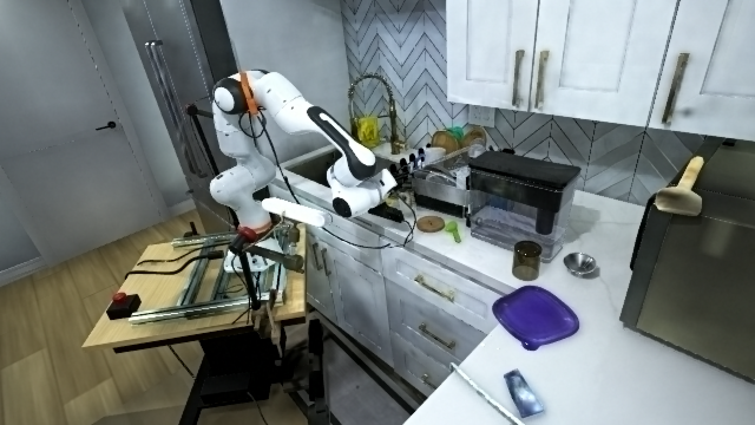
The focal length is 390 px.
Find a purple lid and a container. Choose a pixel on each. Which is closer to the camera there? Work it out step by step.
Purple lid: at (524, 316), depth: about 93.5 cm
Container: at (513, 169), depth: about 106.8 cm
Compare the depths: 93.5 < 106.8
Answer: purple lid
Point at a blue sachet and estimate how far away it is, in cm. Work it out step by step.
Pixel: (518, 394)
Edge pixels: (511, 370), (534, 415)
Apparent size = sqrt((534 - 511)^2 + (415 - 370)^2) = 51 px
Real size: about 10.0 cm
Depth = focal length * real size / apparent size = 390 * 10.0 / 51 = 76.5 cm
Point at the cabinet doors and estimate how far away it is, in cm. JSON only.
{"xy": [356, 278], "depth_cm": 170.1}
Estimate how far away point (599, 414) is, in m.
0.716
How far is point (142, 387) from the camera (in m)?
2.003
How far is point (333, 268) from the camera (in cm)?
182.1
